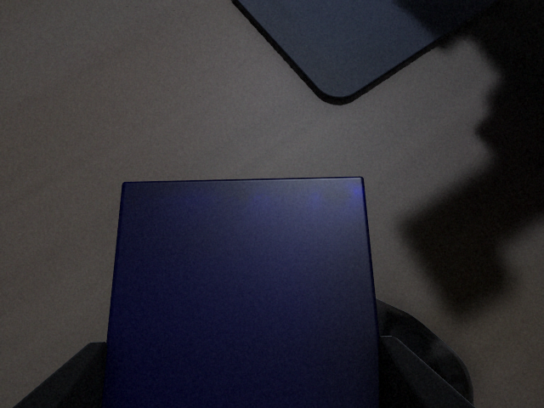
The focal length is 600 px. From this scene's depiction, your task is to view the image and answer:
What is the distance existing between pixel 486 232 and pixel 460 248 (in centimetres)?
1.3

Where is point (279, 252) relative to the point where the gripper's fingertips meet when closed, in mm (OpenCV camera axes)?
(7, -20, 4)

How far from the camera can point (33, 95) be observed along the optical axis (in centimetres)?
24.5

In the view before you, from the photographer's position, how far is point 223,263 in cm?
11.4

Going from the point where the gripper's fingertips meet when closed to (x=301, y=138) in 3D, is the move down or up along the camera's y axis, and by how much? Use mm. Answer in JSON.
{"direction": "up", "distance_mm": 56}

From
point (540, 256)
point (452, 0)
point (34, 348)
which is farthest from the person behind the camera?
point (452, 0)

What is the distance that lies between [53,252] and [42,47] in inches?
3.72

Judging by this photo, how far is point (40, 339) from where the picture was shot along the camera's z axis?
203 mm

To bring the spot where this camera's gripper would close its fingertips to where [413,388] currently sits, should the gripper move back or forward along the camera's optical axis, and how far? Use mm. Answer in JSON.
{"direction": "back", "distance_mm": 25}

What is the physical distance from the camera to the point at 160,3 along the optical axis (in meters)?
0.27

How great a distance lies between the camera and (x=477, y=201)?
0.23 meters

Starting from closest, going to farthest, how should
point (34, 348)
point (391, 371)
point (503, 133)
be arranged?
1. point (391, 371)
2. point (34, 348)
3. point (503, 133)

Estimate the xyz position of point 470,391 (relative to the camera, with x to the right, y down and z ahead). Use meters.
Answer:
(0.064, 0.060, 0.192)

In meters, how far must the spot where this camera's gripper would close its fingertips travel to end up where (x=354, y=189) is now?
0.04

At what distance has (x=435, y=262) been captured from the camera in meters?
0.22

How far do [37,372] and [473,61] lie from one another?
21.3 cm

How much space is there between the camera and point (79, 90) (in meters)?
0.25

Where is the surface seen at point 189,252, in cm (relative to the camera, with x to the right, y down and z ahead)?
(-1.6, 0.9, 11.5)

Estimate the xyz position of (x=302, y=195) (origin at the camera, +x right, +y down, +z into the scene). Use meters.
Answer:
(0.006, -0.002, 0.121)

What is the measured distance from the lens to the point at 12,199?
225mm

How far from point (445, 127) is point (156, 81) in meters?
0.12

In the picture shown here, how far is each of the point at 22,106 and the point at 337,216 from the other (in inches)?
6.82

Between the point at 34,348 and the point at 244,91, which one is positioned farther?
the point at 244,91

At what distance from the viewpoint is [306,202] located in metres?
0.12

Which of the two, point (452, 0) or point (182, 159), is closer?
point (182, 159)

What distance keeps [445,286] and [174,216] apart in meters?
0.13

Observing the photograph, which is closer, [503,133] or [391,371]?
[391,371]
